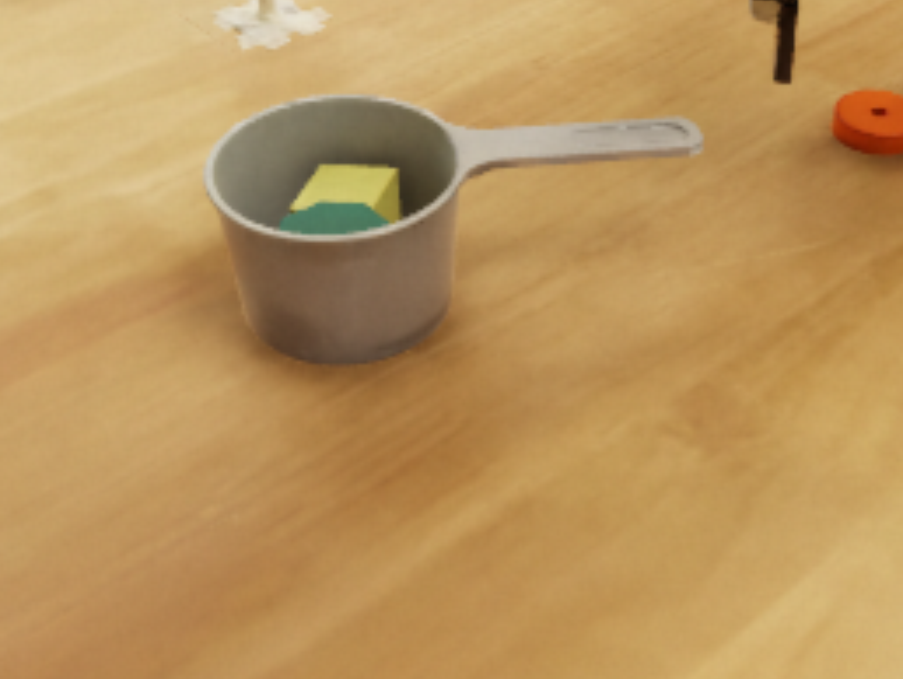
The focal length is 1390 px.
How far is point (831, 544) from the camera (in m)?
0.413
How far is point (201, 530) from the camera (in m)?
0.416
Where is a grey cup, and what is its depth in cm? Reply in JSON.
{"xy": [400, 271], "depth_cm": 44.7}
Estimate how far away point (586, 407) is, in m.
0.457
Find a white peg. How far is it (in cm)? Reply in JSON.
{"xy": [260, 19], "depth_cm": 65.1}
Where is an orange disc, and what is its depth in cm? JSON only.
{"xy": [859, 124], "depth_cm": 57.1}
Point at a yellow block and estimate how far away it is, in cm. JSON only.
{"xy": [379, 183], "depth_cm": 49.0}
